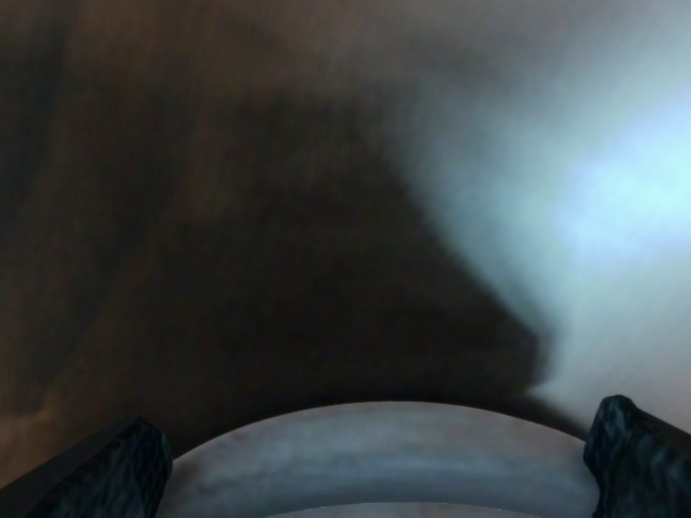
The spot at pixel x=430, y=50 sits 8 cm from the camera.
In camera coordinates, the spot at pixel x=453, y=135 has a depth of 9 cm.
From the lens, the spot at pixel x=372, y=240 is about 9 cm away.
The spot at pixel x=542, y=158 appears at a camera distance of 9 cm.
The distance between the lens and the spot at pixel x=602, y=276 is 10 cm.
